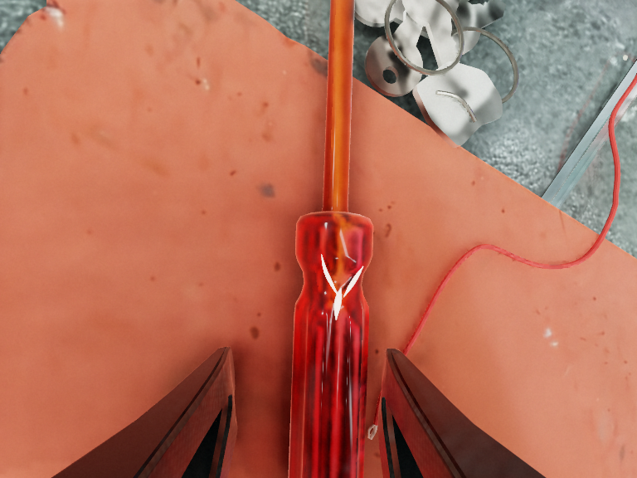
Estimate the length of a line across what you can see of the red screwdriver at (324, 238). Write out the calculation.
Actual span ≈ 2.0 cm
Edge pixels: (296, 238), (373, 240)
Span in pixels = √((373 − 296)² + (240 − 238)²) = 77 px
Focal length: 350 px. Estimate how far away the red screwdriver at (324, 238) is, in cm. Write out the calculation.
Depth = focal length × actual span / span in pixels = 350 × 2.0 / 77 = 9.1 cm
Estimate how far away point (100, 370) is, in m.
0.096
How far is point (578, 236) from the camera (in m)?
0.126
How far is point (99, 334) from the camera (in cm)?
9.6
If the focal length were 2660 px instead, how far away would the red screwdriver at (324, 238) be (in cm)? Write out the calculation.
Depth = focal length × actual span / span in pixels = 2660 × 2.0 / 77 = 69.1 cm
